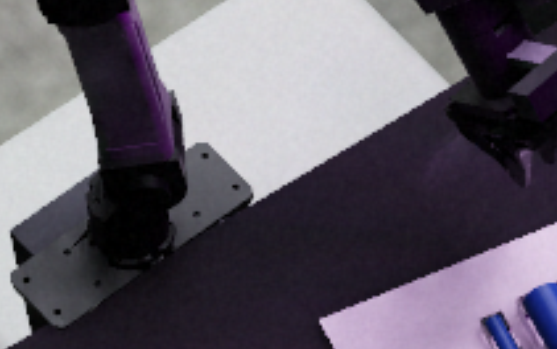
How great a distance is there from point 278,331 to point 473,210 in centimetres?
18.9

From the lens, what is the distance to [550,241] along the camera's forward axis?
12.241ft

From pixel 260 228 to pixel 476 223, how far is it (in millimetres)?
172

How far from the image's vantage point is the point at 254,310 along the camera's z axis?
3722mm

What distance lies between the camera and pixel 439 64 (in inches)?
188.38

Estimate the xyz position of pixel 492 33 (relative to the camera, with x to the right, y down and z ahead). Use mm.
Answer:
(159, -105, 3522)

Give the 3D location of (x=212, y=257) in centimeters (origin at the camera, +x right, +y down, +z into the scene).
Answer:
(-5.2, 6.6, 375.4)

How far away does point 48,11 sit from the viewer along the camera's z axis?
345.0cm

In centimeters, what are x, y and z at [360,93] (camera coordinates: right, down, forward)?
(7.7, -7.6, 447.5)

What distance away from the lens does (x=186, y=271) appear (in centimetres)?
374.8

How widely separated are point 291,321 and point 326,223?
0.313 feet

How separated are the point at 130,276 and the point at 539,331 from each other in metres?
0.333

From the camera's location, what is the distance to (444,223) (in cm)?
375.6

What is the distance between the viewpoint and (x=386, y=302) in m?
3.710

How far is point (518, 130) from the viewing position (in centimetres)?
354.6

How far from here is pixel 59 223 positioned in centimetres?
378.5
